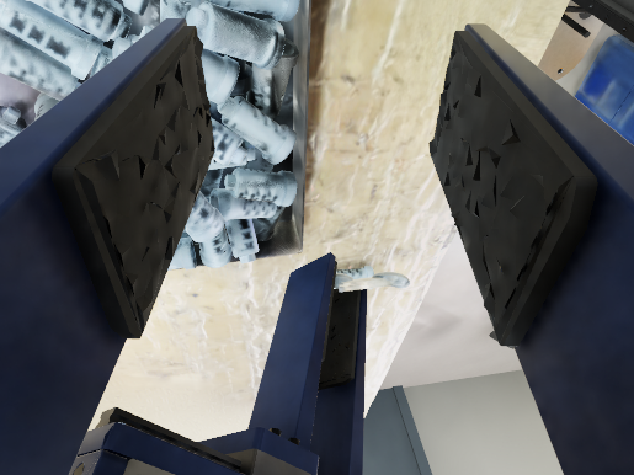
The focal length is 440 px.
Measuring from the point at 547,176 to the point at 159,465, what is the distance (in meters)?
0.10

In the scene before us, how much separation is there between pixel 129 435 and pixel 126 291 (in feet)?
0.20

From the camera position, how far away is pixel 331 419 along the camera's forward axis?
171 millimetres

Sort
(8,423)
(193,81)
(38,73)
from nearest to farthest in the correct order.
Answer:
(8,423), (193,81), (38,73)

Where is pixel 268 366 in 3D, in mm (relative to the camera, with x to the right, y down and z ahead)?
(-19, 52, 176)

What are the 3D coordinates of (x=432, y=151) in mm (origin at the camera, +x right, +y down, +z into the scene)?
(24, -18, 91)

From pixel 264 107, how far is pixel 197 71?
0.360 ft

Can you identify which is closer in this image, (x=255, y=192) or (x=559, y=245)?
(x=559, y=245)

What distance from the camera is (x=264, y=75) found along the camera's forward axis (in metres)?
0.18

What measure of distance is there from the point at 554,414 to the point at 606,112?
5.188 feet

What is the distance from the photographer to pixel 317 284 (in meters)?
0.19

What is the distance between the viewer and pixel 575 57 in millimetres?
887

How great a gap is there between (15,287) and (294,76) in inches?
6.80

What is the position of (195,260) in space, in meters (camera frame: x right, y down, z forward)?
(-0.066, 0.012, 0.237)

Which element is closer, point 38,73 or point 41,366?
point 41,366

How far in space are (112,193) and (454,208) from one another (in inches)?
2.07

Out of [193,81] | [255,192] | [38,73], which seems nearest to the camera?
[193,81]

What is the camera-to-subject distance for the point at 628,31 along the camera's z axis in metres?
0.62

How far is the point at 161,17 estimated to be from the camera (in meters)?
0.16

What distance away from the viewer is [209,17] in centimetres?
14.1

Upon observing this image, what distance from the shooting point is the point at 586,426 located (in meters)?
0.04

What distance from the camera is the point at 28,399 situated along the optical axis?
0.04 metres

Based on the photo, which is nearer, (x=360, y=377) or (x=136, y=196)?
(x=136, y=196)
